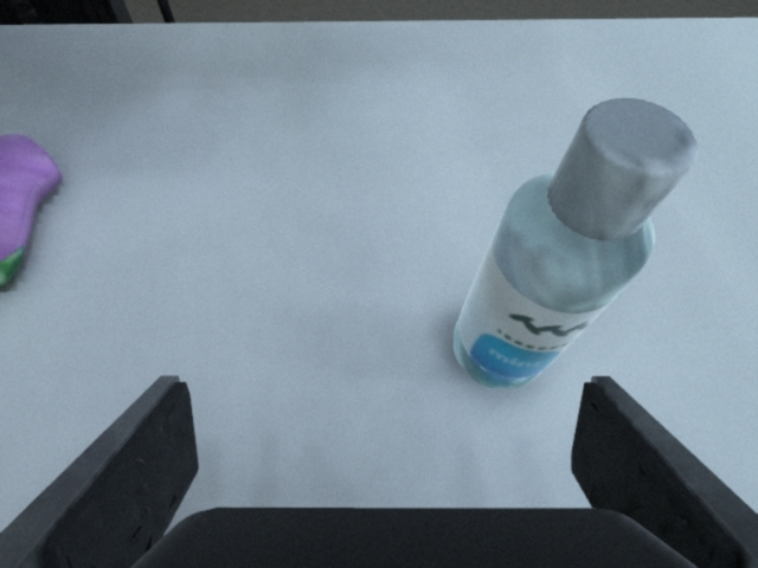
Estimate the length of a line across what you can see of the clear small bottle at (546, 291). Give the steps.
Actual size ≈ 3.7 cm
Opposite edges: (482, 261), (598, 316)
Size in pixels = √((598 - 482)² + (316 - 261)²) = 128 px
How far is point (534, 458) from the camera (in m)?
0.177
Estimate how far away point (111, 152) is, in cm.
25.3
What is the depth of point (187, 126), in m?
0.266
